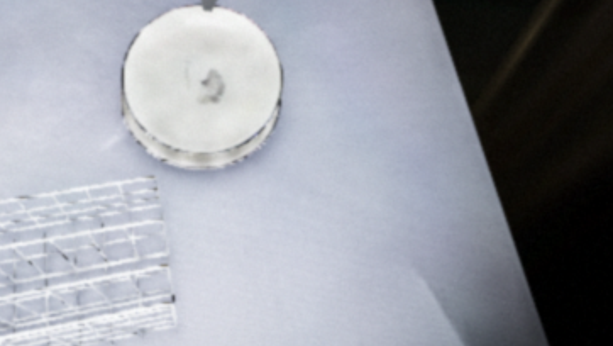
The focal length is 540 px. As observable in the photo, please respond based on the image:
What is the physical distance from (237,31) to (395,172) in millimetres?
248

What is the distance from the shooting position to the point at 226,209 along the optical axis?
580mm

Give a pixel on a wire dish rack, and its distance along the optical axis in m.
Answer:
(46, 289), 0.397 m

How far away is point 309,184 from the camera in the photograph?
608mm

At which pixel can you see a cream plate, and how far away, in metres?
(183, 87), 0.602 metres

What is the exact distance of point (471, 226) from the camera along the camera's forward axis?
621mm

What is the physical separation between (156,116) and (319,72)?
0.211 metres

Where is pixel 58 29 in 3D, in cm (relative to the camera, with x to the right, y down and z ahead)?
(-30.5, -17.6, 63.1)

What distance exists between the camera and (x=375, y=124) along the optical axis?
2.142ft

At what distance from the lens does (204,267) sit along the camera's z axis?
0.552m

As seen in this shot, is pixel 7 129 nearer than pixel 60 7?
Yes

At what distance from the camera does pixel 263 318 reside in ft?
1.783

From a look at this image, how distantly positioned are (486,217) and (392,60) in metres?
0.228

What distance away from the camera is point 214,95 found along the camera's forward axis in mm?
607

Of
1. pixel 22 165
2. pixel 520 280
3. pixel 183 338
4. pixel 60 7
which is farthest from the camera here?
pixel 60 7

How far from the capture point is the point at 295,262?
0.571 metres

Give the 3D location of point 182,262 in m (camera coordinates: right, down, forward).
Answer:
(-0.127, 0.090, 0.550)

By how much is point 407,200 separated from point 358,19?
0.260 m

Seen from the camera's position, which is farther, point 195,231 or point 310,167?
point 310,167
